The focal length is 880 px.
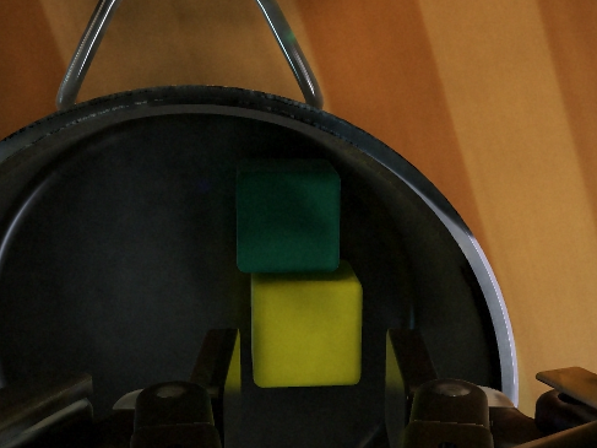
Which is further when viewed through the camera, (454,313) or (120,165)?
(120,165)

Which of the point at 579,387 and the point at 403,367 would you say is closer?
the point at 579,387

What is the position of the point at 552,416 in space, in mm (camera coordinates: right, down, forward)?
(38, 29, 131)

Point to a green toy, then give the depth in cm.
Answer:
(298,241), 20.3 cm

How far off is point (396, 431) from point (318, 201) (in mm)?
59

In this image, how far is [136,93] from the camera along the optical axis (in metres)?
0.160

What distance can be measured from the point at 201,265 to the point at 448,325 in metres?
0.066

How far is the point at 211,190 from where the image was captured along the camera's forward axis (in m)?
0.227

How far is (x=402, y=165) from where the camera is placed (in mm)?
167

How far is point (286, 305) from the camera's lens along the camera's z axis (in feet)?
0.675

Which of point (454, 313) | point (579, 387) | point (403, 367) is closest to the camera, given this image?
point (579, 387)

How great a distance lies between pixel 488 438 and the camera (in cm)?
11.4

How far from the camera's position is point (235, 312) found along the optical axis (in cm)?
23.3

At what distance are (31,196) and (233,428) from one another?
8.9 cm

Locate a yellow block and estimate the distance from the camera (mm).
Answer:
(305, 309), 206 mm

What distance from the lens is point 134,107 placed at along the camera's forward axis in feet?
0.526

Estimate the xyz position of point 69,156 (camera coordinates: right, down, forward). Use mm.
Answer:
(-57, -17, 221)

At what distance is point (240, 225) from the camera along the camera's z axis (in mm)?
202

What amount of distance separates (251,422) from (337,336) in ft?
0.154
